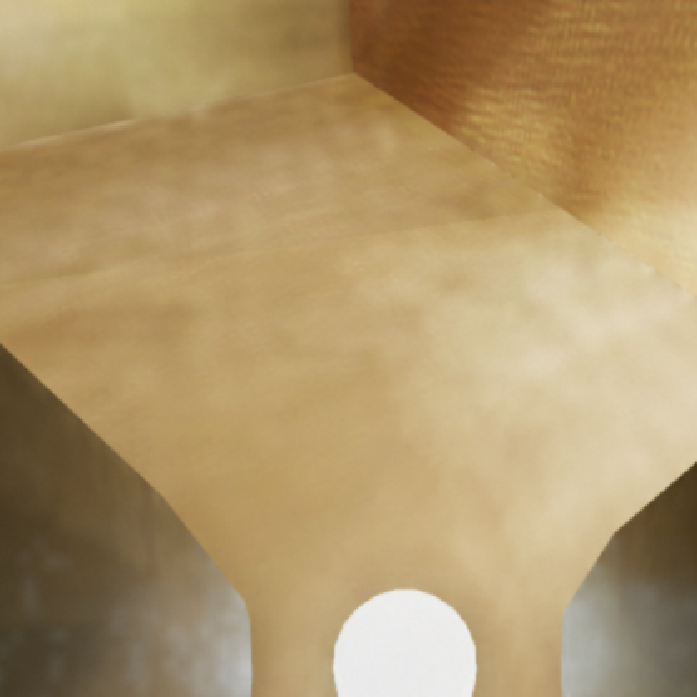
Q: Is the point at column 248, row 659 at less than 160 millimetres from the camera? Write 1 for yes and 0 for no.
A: 1
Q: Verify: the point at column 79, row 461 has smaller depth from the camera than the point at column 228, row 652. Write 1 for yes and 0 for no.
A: 1
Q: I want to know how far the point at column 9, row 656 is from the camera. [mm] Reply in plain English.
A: The point at column 9, row 656 sits about 30 millimetres away.
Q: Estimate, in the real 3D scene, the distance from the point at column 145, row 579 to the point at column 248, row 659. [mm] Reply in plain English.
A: 32 millimetres or so.
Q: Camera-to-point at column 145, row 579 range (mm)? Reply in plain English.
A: Roughly 43 millimetres.
